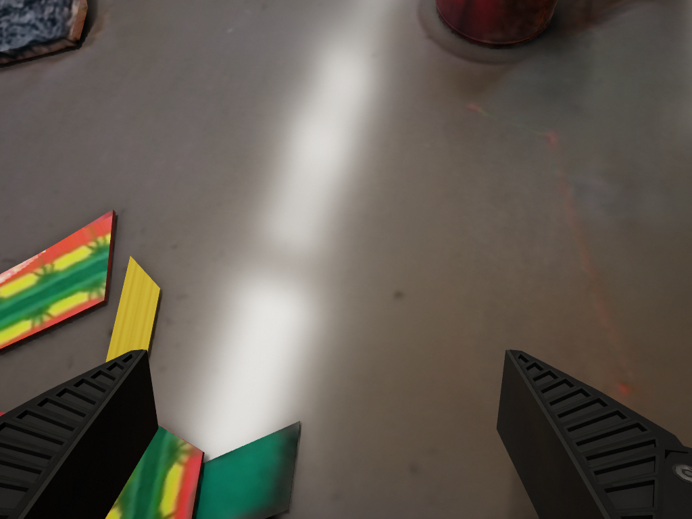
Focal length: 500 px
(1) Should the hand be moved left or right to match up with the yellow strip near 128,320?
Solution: Left.
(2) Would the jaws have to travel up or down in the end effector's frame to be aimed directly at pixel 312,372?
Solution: Down.
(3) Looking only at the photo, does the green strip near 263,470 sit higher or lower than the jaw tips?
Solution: Lower.
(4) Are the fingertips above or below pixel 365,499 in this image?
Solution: Above.
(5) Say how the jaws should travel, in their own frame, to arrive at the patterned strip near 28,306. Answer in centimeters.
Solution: Left by 17.6 cm, down by 3.5 cm, forward by 11.2 cm.
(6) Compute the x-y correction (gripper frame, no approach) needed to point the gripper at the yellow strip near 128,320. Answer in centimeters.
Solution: Left by 11.8 cm, down by 4.2 cm.
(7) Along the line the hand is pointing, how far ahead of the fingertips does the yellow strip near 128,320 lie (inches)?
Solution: 4.3 in.
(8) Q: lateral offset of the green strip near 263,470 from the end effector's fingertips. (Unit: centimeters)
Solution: Left by 3.6 cm.
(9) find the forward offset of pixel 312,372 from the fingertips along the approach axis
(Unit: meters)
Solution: 0.092 m.
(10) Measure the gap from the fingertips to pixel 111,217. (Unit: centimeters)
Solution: 20.6 cm.
